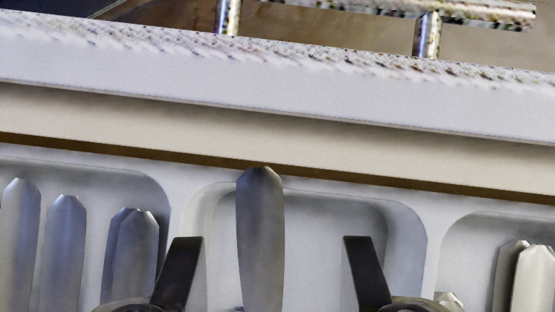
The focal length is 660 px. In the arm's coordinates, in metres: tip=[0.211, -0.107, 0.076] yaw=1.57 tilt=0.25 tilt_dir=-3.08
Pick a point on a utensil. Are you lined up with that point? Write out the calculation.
Utensil: pixel (59, 281)
Where the gripper would land: (276, 231)
Error right in the image ≈ -0.094 m
Error up in the image ≈ -0.028 m
Image right, in the arm's axes = (cos(yaw), sin(yaw)) = (cos(1.57), sin(1.57)) = (0.001, 1.000)
Image up, in the arm's axes = (-sin(yaw), cos(yaw)) = (-1.000, 0.001)
Move = error right · image right + error up · image up = -0.094 · (0.001, 1.000) + (-0.028) · (-1.000, 0.001) = (0.028, -0.094) m
Target = tip + move = (0.211, -0.107) + (0.028, -0.094) = (0.239, -0.201) m
Length of the move = √(0.028² + (-0.094)²) = 0.098 m
Lined up (within 0.02 m)? 0.098 ≥ 0.02, so no
